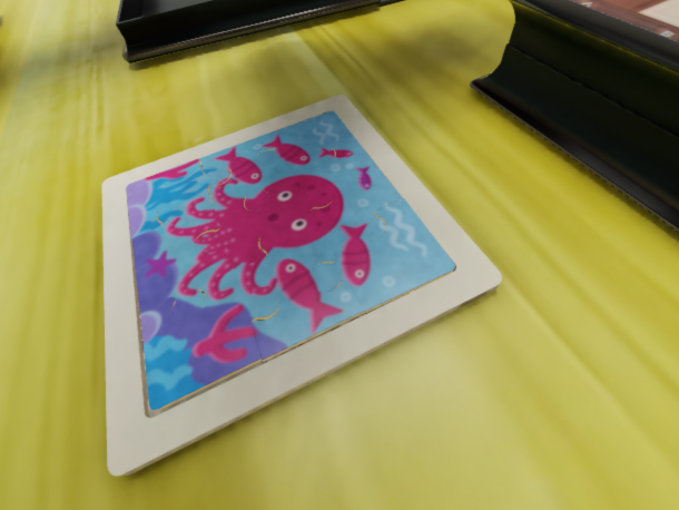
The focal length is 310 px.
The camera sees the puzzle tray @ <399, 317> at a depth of 3 inches.
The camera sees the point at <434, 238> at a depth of 4 inches.
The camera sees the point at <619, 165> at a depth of 4 inches.
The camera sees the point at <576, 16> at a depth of 4 inches.
